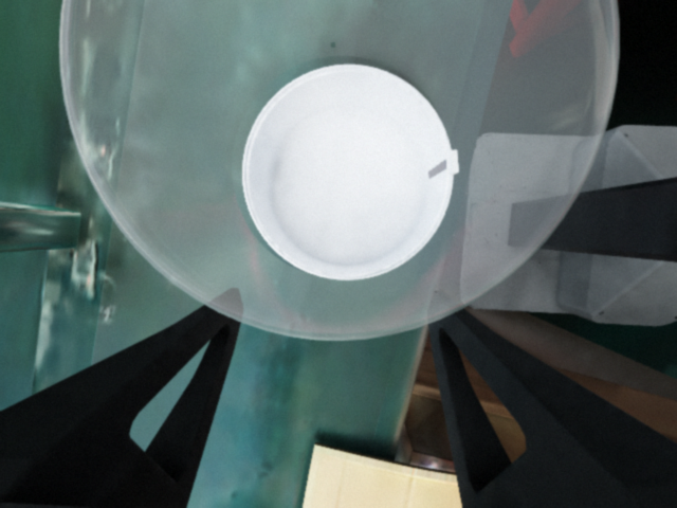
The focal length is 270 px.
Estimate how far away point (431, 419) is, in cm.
37.6
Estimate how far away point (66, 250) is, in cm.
30.8
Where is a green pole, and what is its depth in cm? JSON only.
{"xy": [14, 231], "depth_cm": 24.7}
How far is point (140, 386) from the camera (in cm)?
6.2
